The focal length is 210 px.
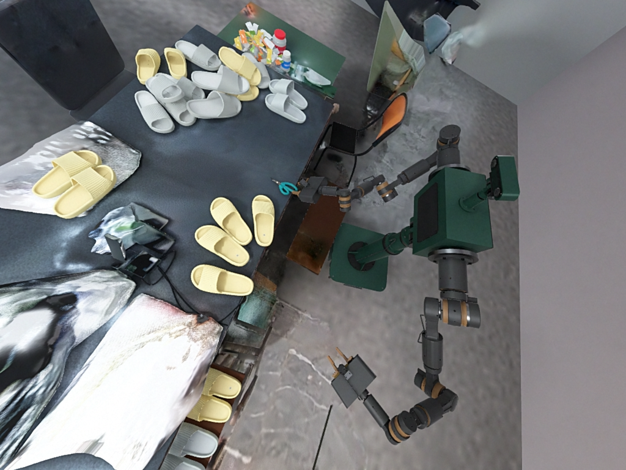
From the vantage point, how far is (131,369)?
28.31 inches

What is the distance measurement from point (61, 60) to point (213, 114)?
2.720 ft

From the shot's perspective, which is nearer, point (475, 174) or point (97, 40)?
point (475, 174)

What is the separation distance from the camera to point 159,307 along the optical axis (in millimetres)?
806

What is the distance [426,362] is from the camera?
808 mm

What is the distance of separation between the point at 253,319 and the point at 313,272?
0.614 metres

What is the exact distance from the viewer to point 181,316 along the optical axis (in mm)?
814

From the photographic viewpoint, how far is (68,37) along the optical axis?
106.2 centimetres

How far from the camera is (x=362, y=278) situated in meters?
1.659

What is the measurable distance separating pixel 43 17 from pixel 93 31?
224 mm

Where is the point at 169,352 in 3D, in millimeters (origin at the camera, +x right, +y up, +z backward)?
(-524, -428, -756)

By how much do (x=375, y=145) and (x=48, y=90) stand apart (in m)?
1.963

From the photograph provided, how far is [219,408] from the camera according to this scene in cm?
103.1

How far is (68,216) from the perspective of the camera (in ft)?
2.617

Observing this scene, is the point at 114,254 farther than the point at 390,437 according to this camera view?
Yes

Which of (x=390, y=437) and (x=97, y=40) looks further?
(x=97, y=40)

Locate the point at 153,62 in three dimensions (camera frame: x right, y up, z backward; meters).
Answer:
(-0.847, 0.911, -1.096)

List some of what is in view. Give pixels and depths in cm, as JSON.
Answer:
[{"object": "large grey slipper", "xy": [216, 109], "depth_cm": 110.1}]
